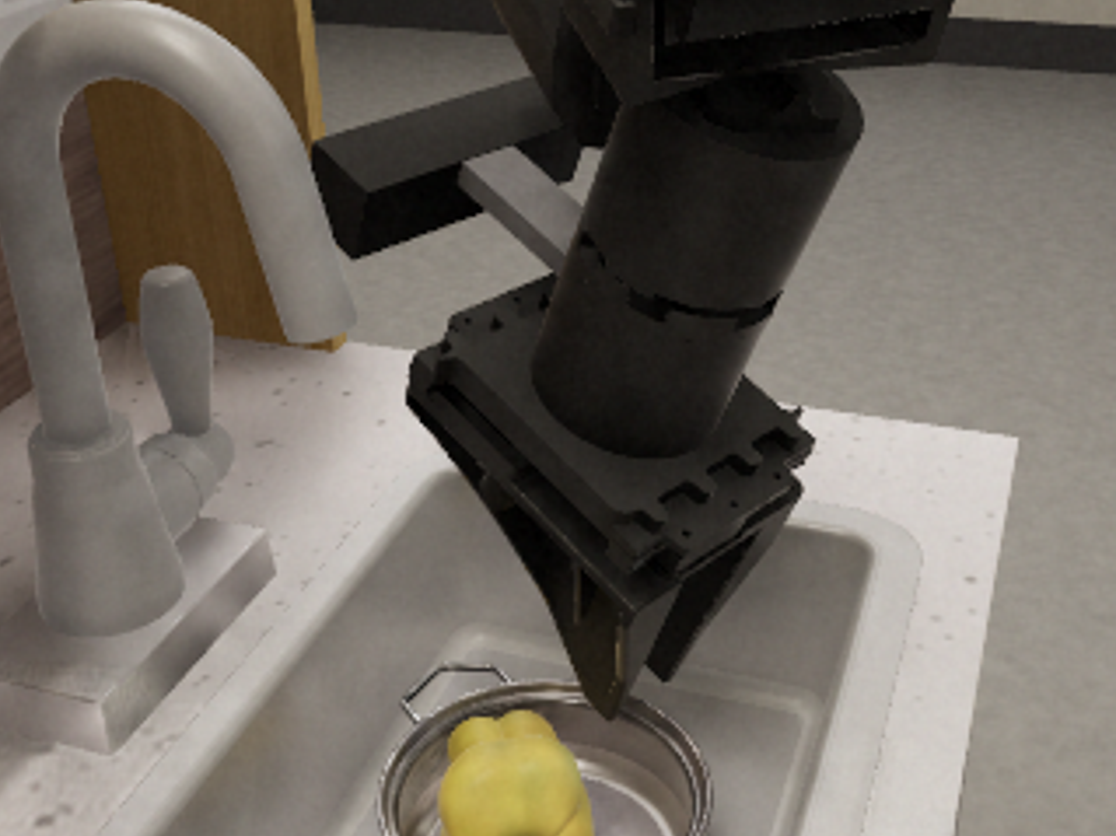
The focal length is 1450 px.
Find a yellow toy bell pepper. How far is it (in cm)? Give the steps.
Position in the image: (519, 806)
Edges: (437, 812), (587, 797)
Apparent size = sqrt((587 - 437)^2 + (812 - 797)^2) = 151 px
Real size: about 4.4 cm
Depth = focal length * real size / apparent size = 1450 * 4.4 / 151 = 42.3 cm
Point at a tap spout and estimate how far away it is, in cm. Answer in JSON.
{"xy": [173, 36], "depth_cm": 33.3}
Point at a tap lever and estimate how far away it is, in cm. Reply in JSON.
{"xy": [183, 355], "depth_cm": 44.4}
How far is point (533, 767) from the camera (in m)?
0.417
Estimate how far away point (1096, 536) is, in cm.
155.6
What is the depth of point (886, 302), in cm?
209.0
